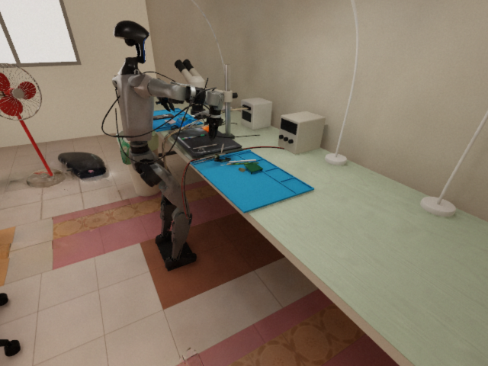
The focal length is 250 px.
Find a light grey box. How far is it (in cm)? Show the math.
Pixel: (258, 117)
Edge pixels: (256, 97), (256, 129)
Span in pixels = 129 - 97 = 32 px
True span ~ 19.3 cm
Depth = focal length * true span / span in pixels = 250 * 19.3 / 32 = 150.8 cm
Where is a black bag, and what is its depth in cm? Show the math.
Pixel: (93, 162)
Edge pixels: (66, 166), (105, 166)
Span in pixels = 105 - 66 = 39 px
True span ~ 37.5 cm
Depth = focal length * true span / span in pixels = 250 * 37.5 / 39 = 240.4 cm
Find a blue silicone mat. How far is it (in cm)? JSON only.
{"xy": [274, 179], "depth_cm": 95.6}
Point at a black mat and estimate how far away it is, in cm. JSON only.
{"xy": [185, 143], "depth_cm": 122.0}
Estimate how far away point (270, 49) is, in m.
1.400
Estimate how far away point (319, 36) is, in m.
1.107
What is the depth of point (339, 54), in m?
1.044
